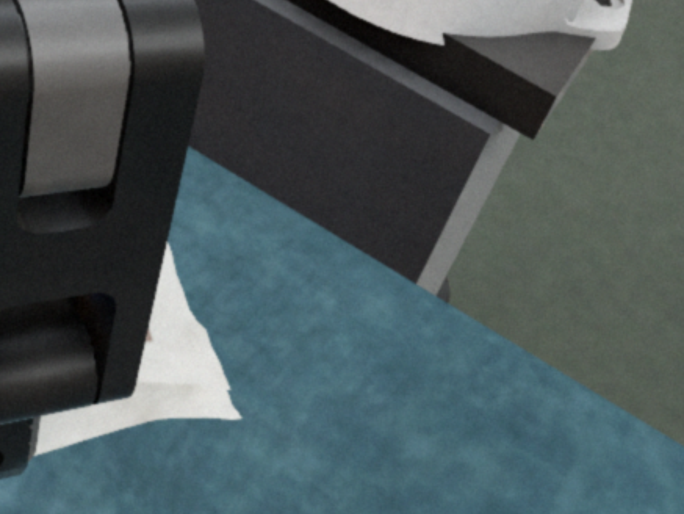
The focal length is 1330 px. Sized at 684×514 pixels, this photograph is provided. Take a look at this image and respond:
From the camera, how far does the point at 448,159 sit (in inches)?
21.06

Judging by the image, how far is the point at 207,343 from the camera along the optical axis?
0.734 ft

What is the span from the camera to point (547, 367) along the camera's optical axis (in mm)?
444

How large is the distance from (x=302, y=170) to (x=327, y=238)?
0.405 feet

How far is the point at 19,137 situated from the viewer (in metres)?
0.124

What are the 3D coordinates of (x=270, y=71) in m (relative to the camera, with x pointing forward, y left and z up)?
(0.550, 0.029, 0.075)

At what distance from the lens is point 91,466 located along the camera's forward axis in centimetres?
37.0

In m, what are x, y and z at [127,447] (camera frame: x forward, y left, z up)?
(0.378, 0.061, -0.054)

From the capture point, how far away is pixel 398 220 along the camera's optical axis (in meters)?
0.566

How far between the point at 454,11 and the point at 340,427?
183 millimetres

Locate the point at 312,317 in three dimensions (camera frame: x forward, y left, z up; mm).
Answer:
(430, 10, -20)

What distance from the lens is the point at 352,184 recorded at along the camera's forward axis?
1.855ft

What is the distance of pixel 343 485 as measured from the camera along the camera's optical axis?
390 millimetres

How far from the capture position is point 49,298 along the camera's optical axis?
143mm
